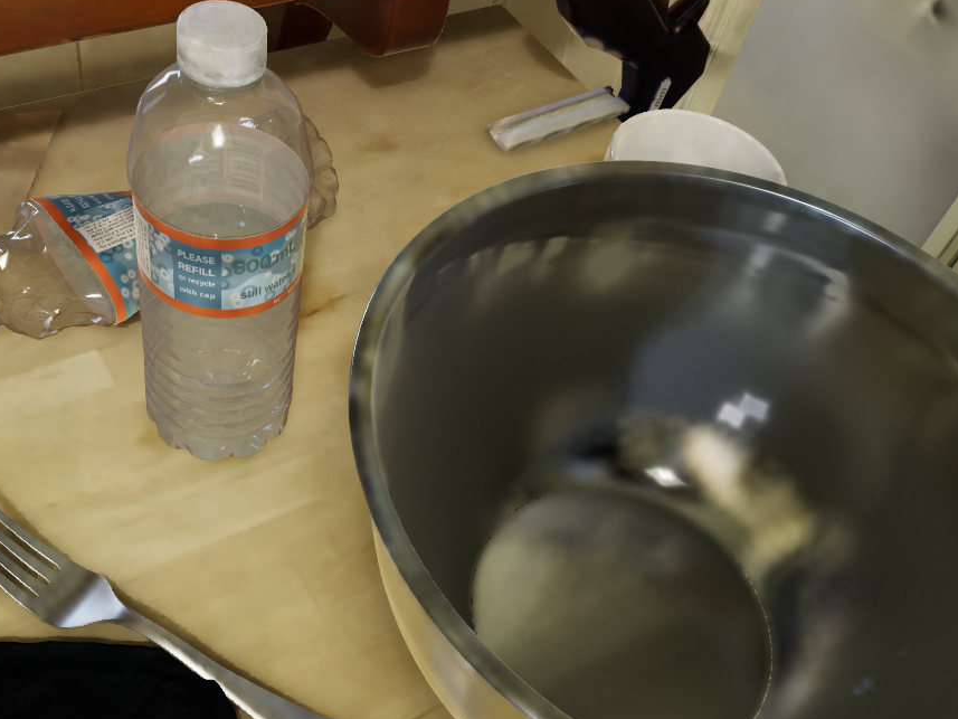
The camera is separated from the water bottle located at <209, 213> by fourteen inches.
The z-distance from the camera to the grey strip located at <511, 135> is twenty-five inches.
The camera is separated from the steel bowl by nineteen inches.
